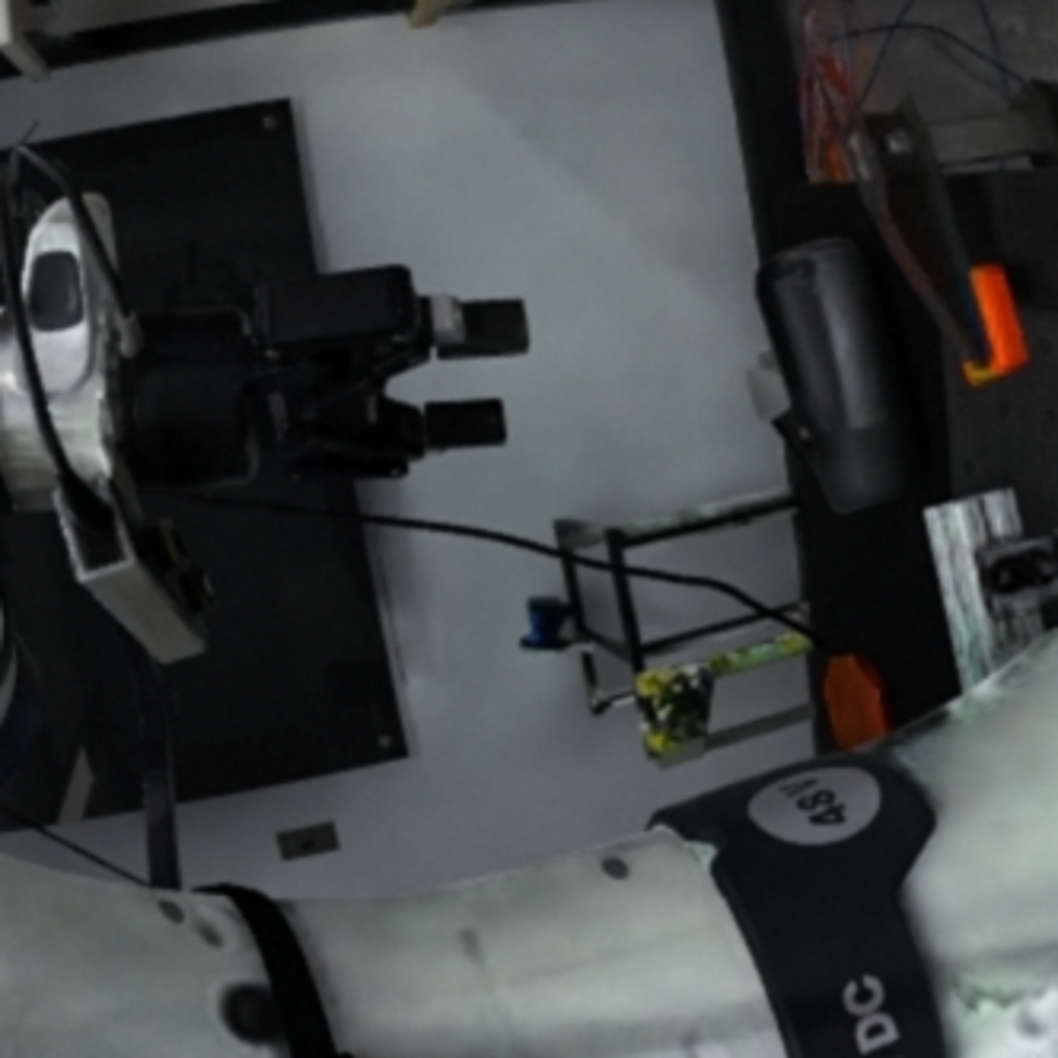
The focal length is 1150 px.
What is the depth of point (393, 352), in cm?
43.6
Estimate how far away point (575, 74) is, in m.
2.09
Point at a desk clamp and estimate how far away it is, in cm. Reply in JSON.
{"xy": [900, 173], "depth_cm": 37.7}
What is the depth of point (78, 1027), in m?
0.18
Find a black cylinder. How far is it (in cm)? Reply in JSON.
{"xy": [839, 425], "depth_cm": 45.9}
